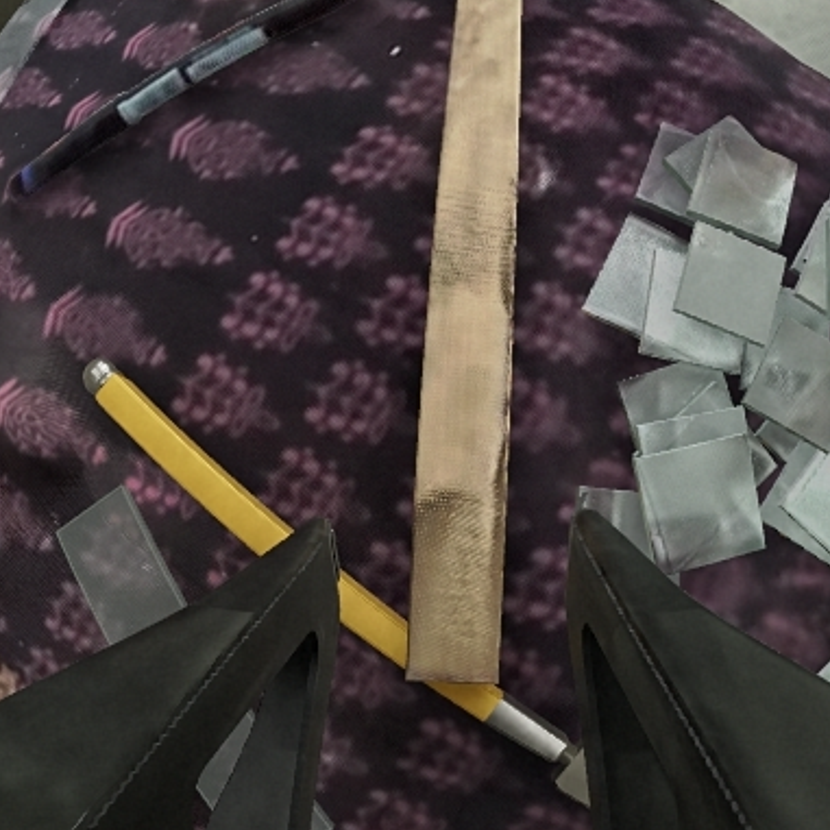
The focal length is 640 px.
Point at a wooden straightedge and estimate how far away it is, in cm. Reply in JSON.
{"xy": [454, 445], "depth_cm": 13.3}
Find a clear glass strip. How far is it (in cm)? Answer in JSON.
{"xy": [9, 46], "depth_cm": 18.7}
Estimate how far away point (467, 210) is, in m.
0.148
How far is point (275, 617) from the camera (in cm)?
6.5
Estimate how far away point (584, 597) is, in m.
0.081
